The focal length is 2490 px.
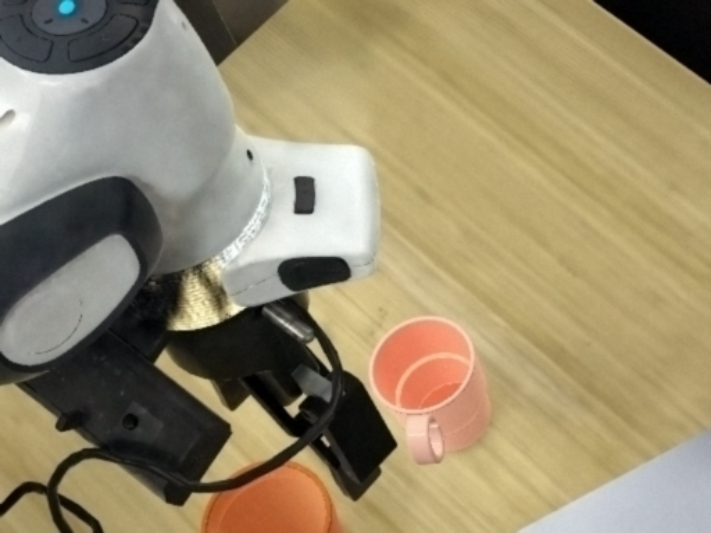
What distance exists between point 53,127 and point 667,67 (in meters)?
0.621

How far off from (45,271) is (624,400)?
20.11 inches

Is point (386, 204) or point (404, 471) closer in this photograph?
point (404, 471)

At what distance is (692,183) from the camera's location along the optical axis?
1.484 metres

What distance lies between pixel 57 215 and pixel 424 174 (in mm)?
566

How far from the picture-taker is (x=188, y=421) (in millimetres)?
1090

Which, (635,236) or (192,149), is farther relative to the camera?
(635,236)

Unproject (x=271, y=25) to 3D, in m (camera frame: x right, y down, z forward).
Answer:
(-0.056, -0.160, 1.647)

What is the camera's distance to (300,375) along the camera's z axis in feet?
3.874

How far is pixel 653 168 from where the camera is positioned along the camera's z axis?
149.8 centimetres

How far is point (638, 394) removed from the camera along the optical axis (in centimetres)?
142.3

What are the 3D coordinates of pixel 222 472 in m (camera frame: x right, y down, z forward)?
(-0.079, 0.123, 1.482)

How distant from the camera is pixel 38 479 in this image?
1.520 meters

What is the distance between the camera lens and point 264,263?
109.7 centimetres

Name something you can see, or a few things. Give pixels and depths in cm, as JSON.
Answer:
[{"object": "pink mug", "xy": [456, 408], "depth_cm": 139.2}]

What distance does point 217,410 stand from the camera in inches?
59.29

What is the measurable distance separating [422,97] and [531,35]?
79 mm

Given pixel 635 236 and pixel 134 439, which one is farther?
pixel 635 236
